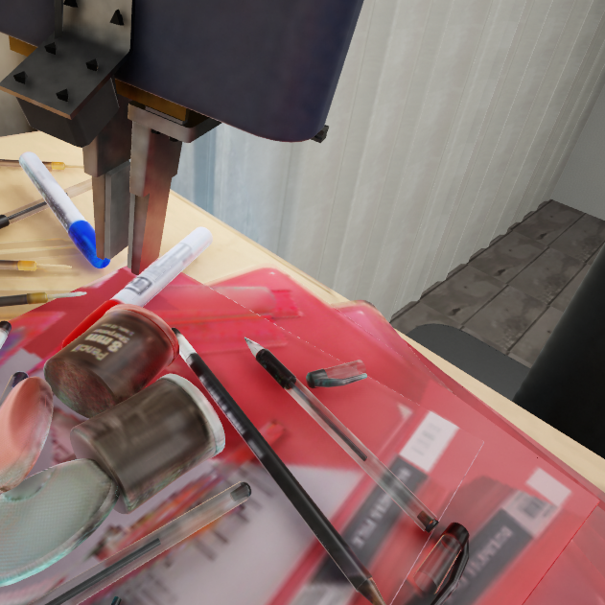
Question: ok so the pen cap at [341, 371] and the red capped marker at [187, 251], which one is further away from the camera in this shot
Answer: the red capped marker

Question: Is point [83, 65] less than 7 cm away from where the picture was taken? Reply YES or NO.
Answer: NO

Question: Depth reading at point [59, 208]? I need it in centimeters.
Answer: 34.6 cm

Question: How far back from the lens is the transparent pen at [149, 546]? I need it in centimeters.
Answer: 17.6 cm

Question: Let me know the depth of the dark cylindrical container at [90, 377]. I need it in centimeters.
Answer: 20.8 cm

